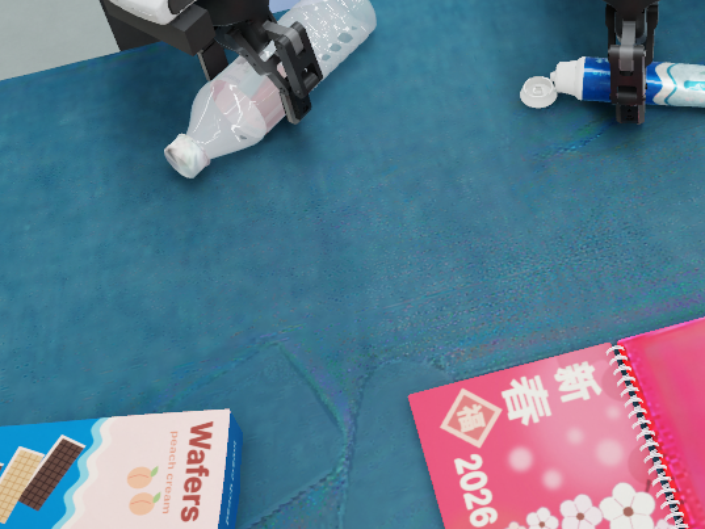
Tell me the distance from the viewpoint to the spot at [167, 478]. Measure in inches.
39.1 inches.
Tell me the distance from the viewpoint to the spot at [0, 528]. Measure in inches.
39.1 inches.
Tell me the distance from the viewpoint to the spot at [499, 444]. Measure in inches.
39.4 inches.
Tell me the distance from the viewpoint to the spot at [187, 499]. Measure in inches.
38.7 inches.
